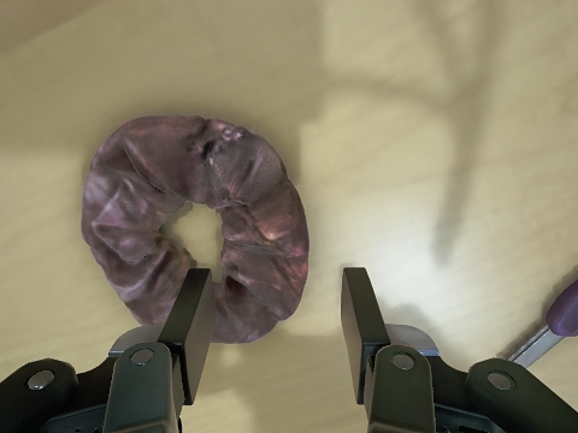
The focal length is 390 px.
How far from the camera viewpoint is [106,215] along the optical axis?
6.21 inches

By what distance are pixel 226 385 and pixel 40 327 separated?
103 mm

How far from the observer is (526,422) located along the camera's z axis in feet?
0.23

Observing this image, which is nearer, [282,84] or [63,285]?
[282,84]

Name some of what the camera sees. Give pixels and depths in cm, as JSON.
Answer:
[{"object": "mauve scrunchie", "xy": [151, 268], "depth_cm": 16.8}]

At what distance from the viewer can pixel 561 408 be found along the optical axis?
0.239 feet

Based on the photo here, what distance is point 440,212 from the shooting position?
176 mm

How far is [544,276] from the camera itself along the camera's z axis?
18.8cm

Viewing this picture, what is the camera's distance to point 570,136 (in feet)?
0.53

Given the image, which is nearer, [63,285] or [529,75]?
[529,75]

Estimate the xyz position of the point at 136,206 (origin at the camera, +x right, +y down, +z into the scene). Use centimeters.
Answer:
(-6.2, -0.4, 15.8)

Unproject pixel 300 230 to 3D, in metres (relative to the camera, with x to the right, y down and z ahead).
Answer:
(0.005, 0.006, 0.161)

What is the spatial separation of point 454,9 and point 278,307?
5.46 inches

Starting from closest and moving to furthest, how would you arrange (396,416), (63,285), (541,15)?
1. (396,416)
2. (541,15)
3. (63,285)

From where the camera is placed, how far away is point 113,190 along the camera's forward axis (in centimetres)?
15.5

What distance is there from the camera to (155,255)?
168 millimetres

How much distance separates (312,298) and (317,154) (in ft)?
0.24

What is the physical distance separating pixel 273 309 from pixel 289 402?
7.8cm
